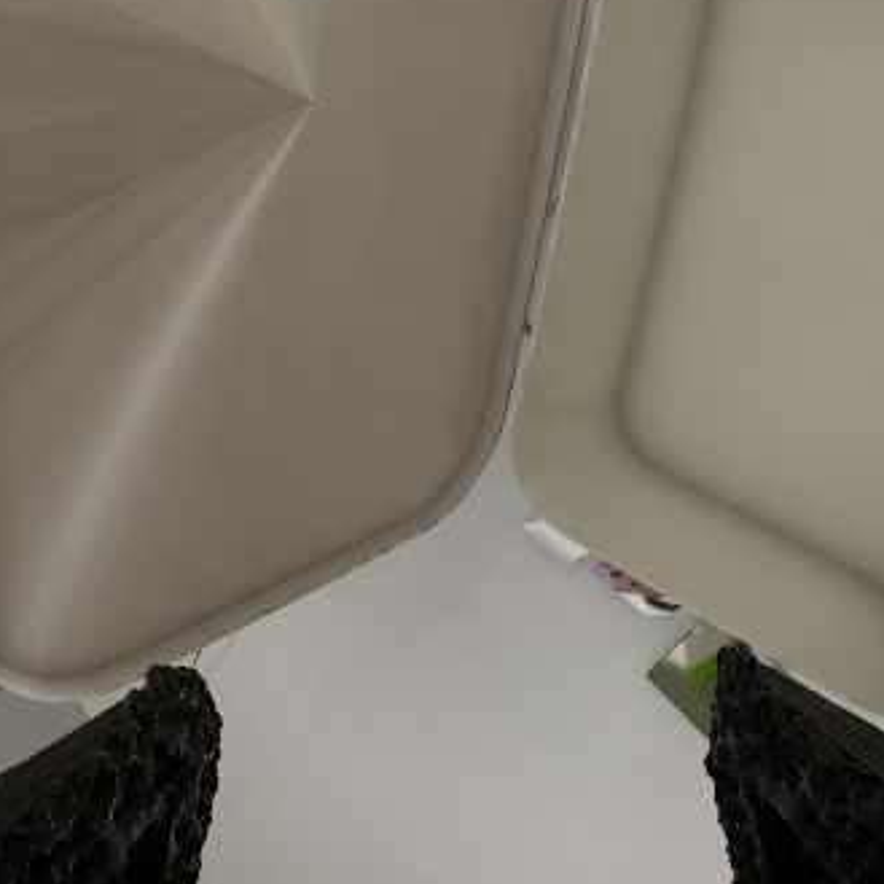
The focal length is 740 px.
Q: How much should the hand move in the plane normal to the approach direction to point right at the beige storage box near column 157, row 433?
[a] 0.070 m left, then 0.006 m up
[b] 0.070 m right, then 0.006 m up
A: [a]
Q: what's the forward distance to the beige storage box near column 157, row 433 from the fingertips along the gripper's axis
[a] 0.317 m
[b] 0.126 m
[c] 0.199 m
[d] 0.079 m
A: [d]
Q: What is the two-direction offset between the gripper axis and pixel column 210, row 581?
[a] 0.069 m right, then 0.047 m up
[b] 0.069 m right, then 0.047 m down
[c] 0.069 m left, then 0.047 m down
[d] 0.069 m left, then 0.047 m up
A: [c]
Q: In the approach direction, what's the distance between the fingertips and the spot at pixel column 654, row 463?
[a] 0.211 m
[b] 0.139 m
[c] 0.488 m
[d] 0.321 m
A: [a]
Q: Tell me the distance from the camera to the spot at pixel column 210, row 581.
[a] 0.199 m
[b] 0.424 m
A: [a]
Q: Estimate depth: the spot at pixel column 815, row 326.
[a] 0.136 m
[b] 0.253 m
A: [b]
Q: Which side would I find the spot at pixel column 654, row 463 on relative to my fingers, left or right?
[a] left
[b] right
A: [b]
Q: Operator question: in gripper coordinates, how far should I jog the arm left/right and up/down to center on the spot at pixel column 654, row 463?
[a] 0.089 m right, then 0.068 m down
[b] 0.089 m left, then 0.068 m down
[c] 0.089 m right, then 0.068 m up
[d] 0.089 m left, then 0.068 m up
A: [a]
